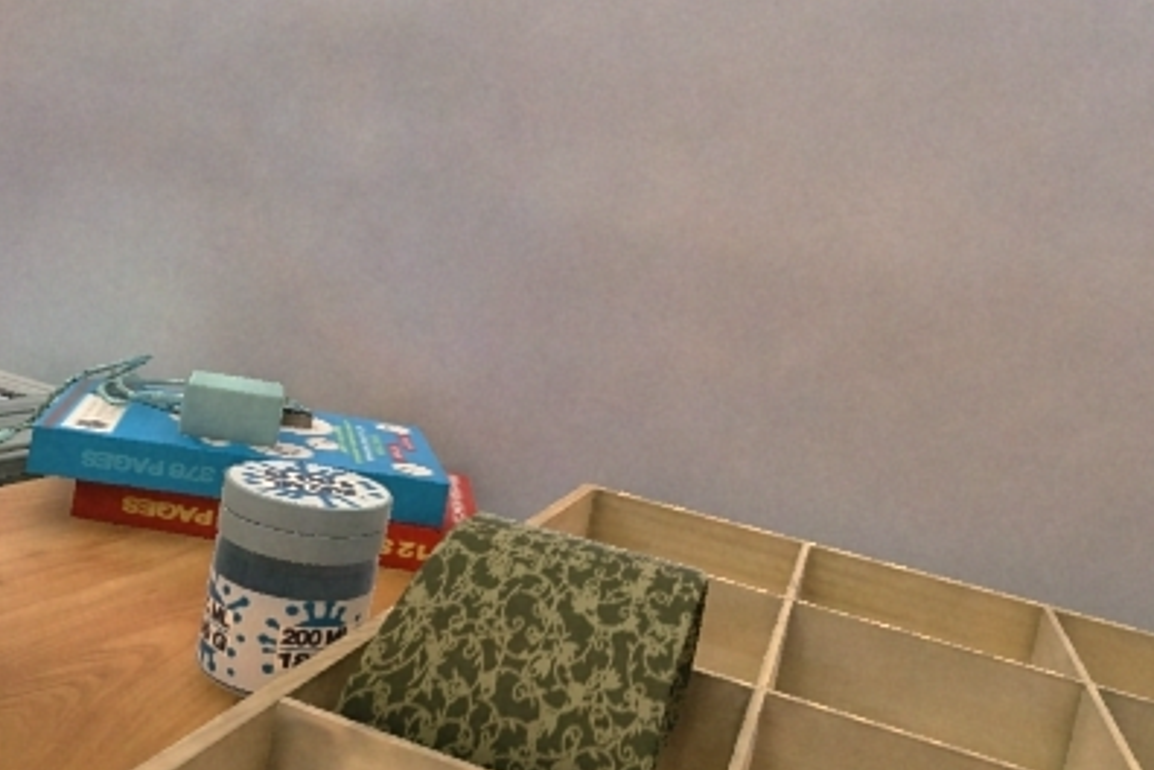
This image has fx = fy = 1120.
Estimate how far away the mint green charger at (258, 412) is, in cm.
55.1
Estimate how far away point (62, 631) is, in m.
0.408
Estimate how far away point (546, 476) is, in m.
0.678
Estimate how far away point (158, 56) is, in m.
0.762
